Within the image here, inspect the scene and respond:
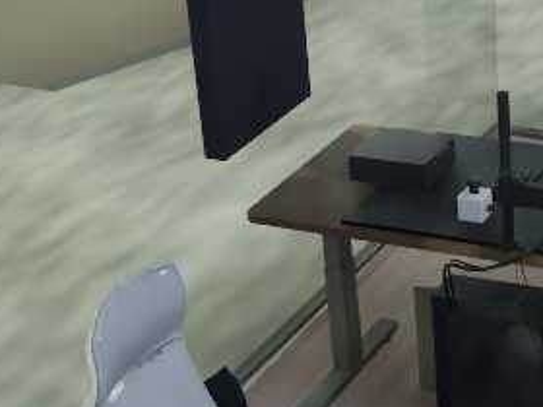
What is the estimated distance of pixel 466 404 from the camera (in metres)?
4.40

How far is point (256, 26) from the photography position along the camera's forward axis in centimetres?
450.1

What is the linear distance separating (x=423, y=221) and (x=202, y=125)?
28.80 inches

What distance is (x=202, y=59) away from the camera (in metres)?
4.34

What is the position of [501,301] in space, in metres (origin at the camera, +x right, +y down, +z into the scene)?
(0.643, 0.275, 4.326)

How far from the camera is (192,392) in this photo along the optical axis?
3309mm

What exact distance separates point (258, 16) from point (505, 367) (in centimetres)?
122.7

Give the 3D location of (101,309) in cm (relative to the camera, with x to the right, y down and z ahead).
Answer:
(-31.8, 19.9, 296.4)

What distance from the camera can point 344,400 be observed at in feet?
15.58

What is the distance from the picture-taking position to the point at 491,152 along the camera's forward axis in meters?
4.51

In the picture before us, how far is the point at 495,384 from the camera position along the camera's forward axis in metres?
4.32

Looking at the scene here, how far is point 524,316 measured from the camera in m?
4.21

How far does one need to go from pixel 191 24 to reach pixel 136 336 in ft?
4.72

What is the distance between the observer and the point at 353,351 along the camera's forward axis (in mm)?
4772

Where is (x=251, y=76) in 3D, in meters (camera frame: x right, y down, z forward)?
(-0.059, -0.368, 4.515)
